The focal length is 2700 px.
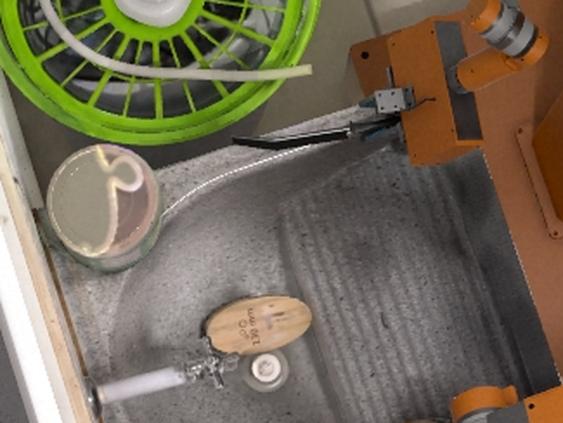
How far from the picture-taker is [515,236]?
3.941 m

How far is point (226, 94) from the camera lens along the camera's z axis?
3574mm

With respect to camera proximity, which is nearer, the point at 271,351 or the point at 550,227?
the point at 271,351

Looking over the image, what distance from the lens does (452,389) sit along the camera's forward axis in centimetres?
329.7

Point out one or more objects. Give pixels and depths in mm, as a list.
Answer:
- green plastic basket (283,56): 3560 mm
- white plastic hub (139,4): 3573 mm
- wooden scrub brush (276,326): 3395 mm
- green tin can (97,221): 3125 mm

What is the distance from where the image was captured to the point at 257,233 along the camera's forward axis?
11.186 feet

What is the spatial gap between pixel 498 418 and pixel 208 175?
582mm

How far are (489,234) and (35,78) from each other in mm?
673

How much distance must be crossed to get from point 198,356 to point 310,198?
0.809 ft

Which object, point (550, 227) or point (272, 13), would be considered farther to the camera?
point (550, 227)

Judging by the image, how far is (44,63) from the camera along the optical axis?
364.1cm

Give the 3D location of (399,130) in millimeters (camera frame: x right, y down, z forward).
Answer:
(140, -96, 3203)

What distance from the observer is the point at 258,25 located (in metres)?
3.733

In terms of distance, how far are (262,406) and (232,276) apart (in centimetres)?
16.8

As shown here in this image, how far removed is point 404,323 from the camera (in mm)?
3323

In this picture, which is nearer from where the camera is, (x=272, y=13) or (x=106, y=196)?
(x=106, y=196)

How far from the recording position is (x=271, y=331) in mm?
3395

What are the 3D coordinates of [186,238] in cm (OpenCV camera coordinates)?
(-11.8, 3.3, 336.1)
